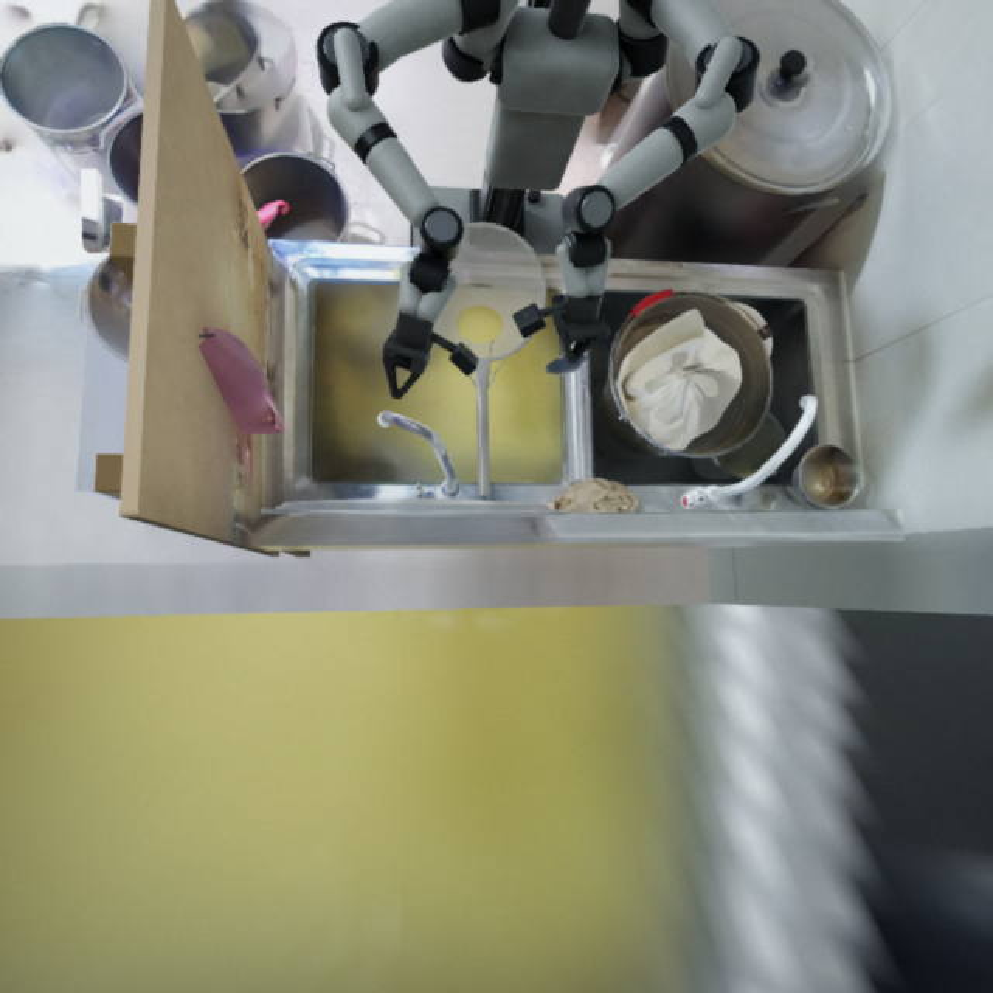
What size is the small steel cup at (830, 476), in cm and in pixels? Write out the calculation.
Actual size ≈ 13.1 cm
Endpoints: (800, 462), (857, 490)
Apparent size = √((857 - 800)² + (490 - 462)²) = 64 px
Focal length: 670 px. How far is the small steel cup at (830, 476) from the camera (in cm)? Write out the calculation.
Distance from the camera = focal length × actual size / apparent size = 670 × 13.1 / 64 = 137.1 cm
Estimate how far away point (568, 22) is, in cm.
107.5
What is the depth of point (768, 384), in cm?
128.2
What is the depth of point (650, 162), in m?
0.95
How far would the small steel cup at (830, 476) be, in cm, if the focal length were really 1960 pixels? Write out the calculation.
Distance from the camera = focal length × actual size / apparent size = 1960 × 13.1 / 64 = 401.2 cm
